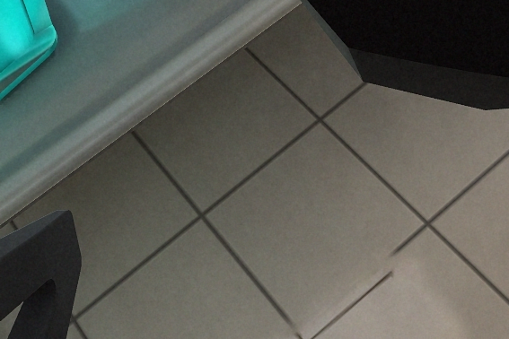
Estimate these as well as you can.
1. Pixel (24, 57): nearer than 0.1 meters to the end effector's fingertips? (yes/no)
No.
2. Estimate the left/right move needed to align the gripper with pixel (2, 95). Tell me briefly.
Probably 0.174 meters left.
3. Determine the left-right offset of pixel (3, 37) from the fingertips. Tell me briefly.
0.169 meters left, more or less.
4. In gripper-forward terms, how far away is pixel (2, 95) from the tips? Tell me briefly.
Something like 0.239 meters.
